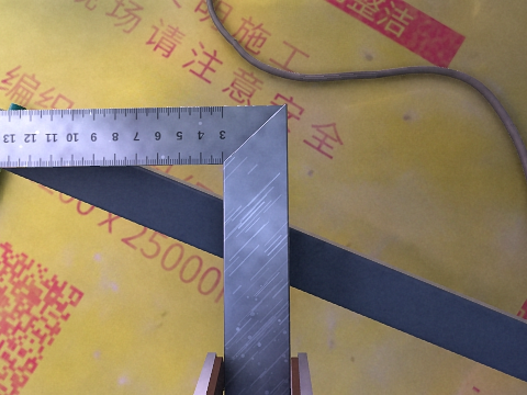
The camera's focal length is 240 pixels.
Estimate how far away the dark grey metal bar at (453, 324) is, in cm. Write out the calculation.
True size ≈ 3.1 cm
Edges: (444, 348), (466, 295)
Size in pixels = √((466 - 444)² + (348 - 295)²) = 57 px
Distance from the camera = focal length × true size / size in pixels = 240 × 3.1 / 57 = 13.1 cm
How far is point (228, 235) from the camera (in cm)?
10.4
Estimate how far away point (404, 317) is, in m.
0.129
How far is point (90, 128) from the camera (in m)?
0.111
